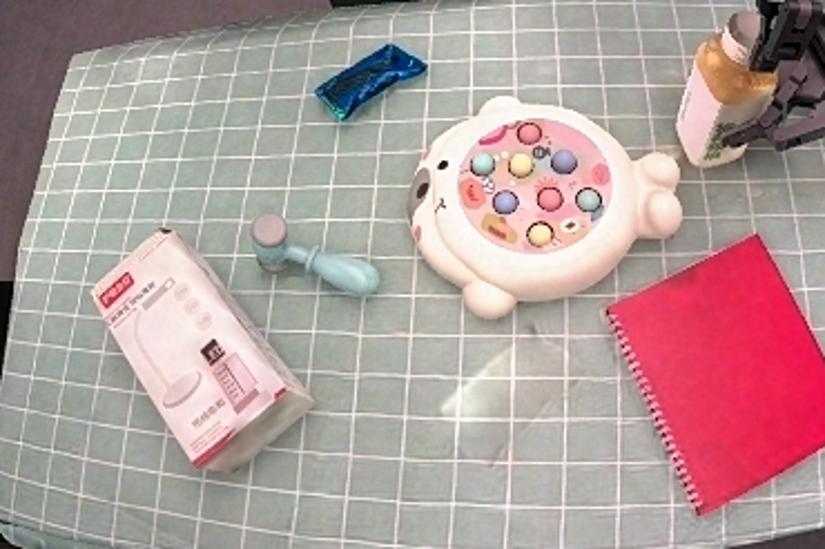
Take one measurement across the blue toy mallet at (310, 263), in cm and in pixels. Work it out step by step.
Actual size: about 12.3 cm
Opposite edges: (250, 230), (366, 294)
Size in pixels = sqrt((366 - 250)^2 + (294 - 230)^2) = 132 px
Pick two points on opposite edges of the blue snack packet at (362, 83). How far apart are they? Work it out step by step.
Actual size: about 10.9 cm
Opposite edges: (328, 104), (410, 55)
Size in pixels = sqrt((410 - 328)^2 + (104 - 55)^2) = 96 px
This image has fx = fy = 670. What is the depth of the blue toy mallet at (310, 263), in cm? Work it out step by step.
Depth = focal length * actual size / size in pixels = 670 * 12.3 / 132 = 62.4 cm
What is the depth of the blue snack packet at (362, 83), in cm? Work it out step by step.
Depth = focal length * actual size / size in pixels = 670 * 10.9 / 96 = 76.1 cm
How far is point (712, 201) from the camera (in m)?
0.617
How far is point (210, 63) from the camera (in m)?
0.809
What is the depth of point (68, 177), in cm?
77.4
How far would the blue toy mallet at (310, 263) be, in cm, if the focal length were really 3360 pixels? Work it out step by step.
Depth = focal length * actual size / size in pixels = 3360 * 12.3 / 132 = 313.1 cm
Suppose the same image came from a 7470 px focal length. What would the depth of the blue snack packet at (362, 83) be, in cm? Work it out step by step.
Depth = focal length * actual size / size in pixels = 7470 * 10.9 / 96 = 848.2 cm
